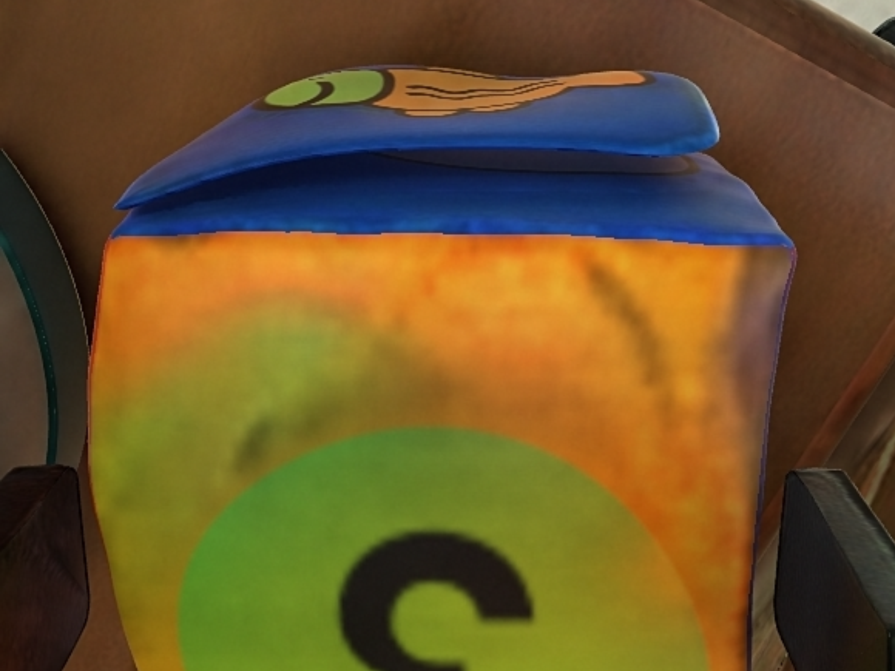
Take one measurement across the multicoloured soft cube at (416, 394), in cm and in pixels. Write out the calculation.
Actual span ≈ 7.3 cm
Edges: (88, 394), (771, 394)
Span in pixels = 771 - 88 = 683 px
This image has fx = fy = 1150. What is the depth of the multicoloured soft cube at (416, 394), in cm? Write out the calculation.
Depth = focal length * actual span / span in pixels = 1150 * 7.3 / 683 = 12.3 cm
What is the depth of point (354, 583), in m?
0.127
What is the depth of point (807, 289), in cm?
20.1
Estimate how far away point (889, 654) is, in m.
0.104
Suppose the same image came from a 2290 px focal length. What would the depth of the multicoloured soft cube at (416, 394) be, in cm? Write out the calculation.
Depth = focal length * actual span / span in pixels = 2290 * 7.3 / 683 = 24.5 cm
